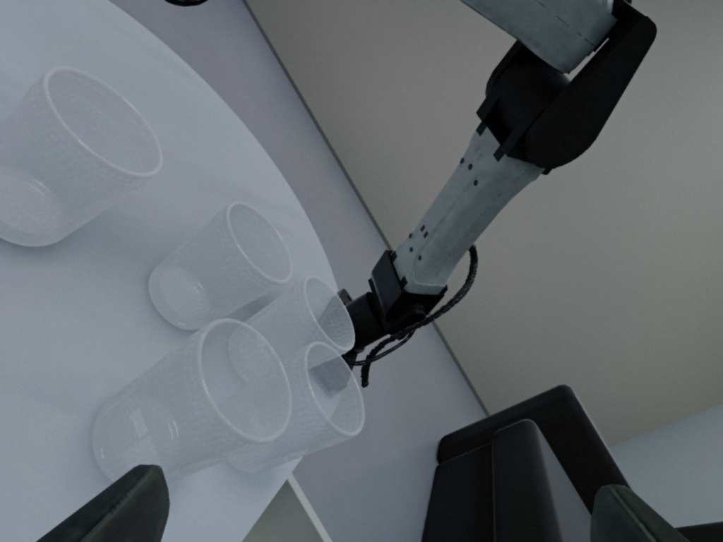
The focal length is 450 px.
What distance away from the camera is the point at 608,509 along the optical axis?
0.286 feet

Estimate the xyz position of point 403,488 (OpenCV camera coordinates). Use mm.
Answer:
(132, 681, 1415)

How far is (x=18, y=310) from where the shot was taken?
0.901 ft

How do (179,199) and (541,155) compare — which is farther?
(179,199)

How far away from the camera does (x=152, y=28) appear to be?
1.582 metres

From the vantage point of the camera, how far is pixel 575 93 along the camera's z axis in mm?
338

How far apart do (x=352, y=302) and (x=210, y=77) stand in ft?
5.172

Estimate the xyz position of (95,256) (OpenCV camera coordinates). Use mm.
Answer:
(-205, -11, 347)

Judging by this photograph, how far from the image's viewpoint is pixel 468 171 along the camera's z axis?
43.5cm

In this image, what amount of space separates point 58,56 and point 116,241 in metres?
0.210

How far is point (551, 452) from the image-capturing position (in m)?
1.532

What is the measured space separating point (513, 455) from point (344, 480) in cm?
56.7

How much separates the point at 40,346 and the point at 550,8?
39.4 centimetres

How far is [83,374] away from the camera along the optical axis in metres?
0.290

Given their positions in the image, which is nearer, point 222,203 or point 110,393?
point 110,393

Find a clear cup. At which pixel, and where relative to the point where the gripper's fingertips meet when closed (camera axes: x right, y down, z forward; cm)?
(215, 413), offset (-7.8, 2.6, 13.7)

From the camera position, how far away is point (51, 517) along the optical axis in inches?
9.22

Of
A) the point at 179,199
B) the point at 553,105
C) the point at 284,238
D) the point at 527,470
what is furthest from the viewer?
the point at 527,470
